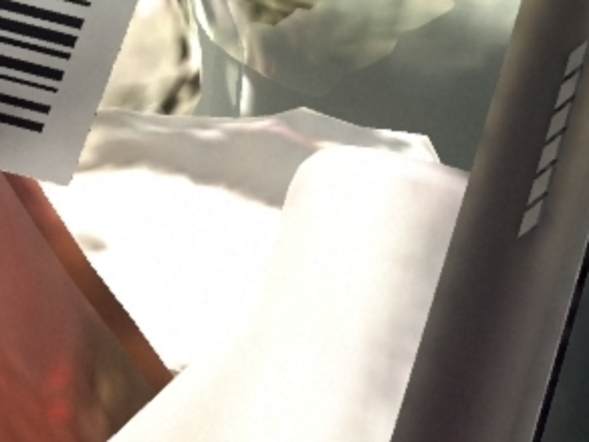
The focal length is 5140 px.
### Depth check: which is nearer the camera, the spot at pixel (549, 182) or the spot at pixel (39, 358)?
The spot at pixel (549, 182)

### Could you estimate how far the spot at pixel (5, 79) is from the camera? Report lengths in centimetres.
57.8 cm

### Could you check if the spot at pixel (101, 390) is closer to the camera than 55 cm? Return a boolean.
False

